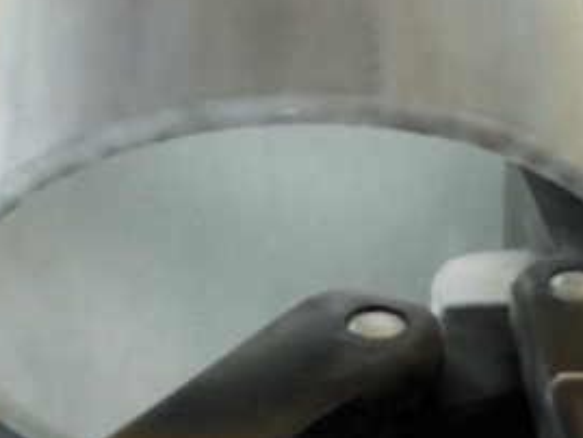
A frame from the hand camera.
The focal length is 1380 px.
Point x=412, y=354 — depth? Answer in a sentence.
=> From the lens, point x=412, y=354 is about 109 mm away.
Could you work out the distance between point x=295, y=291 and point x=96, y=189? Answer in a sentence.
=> The real-world distance between point x=295, y=291 and point x=96, y=189 is approximately 31 mm.
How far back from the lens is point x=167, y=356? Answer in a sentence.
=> The distance from the camera to point x=167, y=356 comes out to 180 mm.
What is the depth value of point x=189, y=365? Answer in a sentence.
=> The distance from the camera to point x=189, y=365 comes out to 181 mm.
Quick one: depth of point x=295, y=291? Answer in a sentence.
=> Seen from the camera, point x=295, y=291 lies at a depth of 191 mm.
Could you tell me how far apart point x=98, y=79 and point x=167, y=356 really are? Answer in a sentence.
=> The Euclidean distance from point x=98, y=79 to point x=167, y=356 measures 65 mm.
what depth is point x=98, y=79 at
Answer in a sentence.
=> The camera is separated from point x=98, y=79 by 123 mm.
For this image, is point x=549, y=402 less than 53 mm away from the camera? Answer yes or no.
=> no
